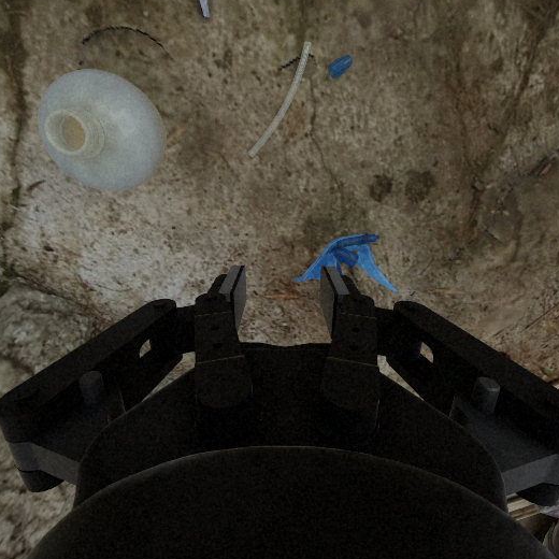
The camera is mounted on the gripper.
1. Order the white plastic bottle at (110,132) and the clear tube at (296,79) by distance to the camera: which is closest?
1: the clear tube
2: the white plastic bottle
2
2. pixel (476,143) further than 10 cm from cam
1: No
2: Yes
2
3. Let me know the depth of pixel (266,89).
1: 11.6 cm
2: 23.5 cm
2
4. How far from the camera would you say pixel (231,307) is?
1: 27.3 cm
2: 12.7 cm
2
